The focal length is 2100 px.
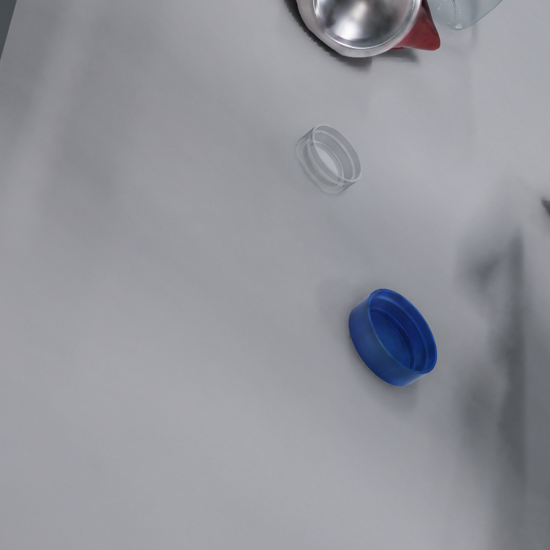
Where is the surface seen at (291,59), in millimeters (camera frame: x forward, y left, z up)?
(959, -8, 98)

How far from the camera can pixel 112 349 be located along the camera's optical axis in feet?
2.49

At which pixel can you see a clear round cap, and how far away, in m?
[318, 155], 0.908 m

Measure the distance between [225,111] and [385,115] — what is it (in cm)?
12.2

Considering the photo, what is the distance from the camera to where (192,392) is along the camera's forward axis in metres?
0.78

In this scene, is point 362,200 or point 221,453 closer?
point 221,453

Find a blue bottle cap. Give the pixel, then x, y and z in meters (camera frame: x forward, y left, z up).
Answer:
(409,349), at (0.895, -0.057, -0.032)

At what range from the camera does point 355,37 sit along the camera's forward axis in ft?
3.23

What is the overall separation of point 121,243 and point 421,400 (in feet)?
0.53

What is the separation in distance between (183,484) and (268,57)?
0.867 ft

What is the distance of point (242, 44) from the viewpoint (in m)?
0.94

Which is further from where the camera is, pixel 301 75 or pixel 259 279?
pixel 301 75

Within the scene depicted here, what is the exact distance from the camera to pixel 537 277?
101.6 cm

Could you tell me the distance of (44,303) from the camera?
2.447ft

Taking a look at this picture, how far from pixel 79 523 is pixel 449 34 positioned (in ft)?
1.53

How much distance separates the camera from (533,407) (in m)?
0.95

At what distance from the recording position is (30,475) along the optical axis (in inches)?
27.36

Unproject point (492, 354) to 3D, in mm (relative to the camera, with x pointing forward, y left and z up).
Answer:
(947, -98, -36)

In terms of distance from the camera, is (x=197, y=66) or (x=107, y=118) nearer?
(x=107, y=118)
